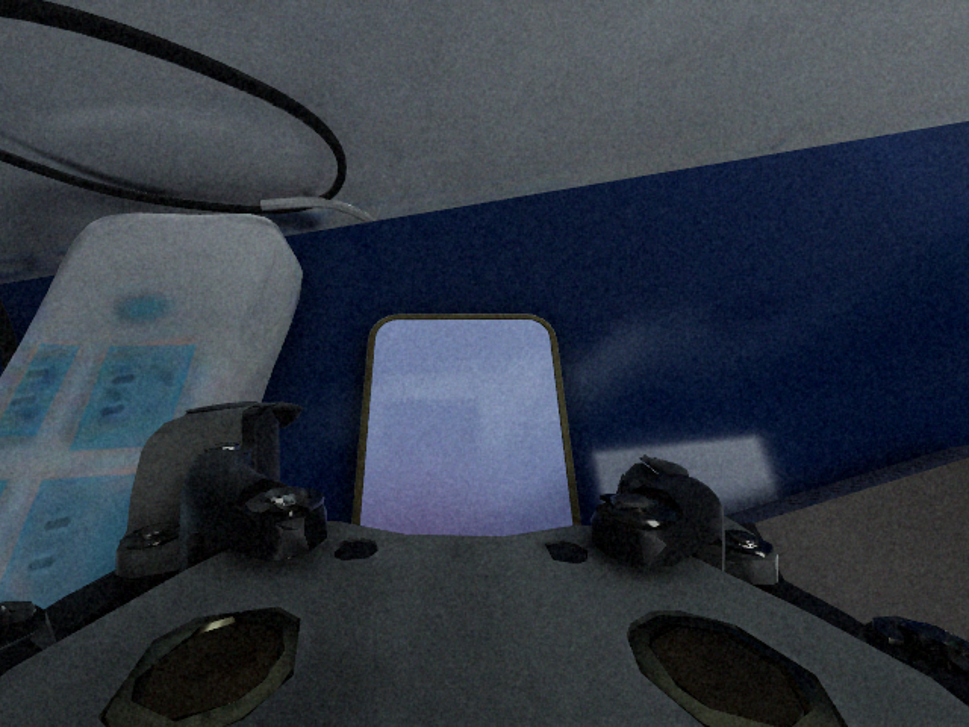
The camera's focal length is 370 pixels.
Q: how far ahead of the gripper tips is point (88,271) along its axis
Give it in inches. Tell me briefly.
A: 0.3in.
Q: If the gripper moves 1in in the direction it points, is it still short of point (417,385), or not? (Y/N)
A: N.
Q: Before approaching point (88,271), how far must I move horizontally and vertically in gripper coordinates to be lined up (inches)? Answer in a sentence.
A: Move 5.2in to the left and 2.9in up.
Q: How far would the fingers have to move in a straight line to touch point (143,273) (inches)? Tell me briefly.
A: approx 5.3in
